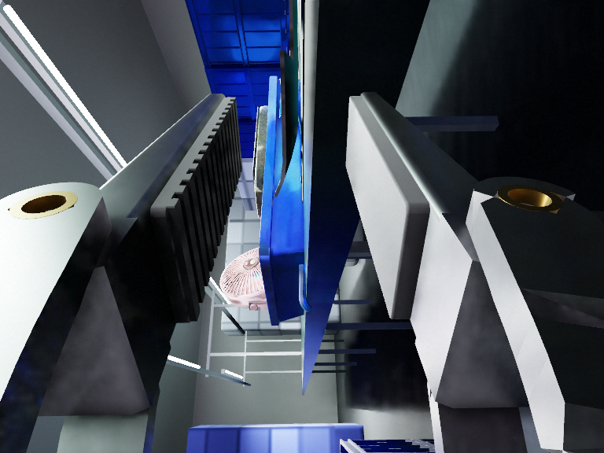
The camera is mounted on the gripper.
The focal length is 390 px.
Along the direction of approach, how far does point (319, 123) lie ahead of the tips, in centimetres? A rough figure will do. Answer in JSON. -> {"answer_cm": 5}
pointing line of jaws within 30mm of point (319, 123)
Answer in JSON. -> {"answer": true}
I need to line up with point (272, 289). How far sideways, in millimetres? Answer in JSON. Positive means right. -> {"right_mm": -29}
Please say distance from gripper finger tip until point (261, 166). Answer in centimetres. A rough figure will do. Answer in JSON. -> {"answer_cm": 44}
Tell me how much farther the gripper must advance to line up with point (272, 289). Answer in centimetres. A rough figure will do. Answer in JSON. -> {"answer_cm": 26}
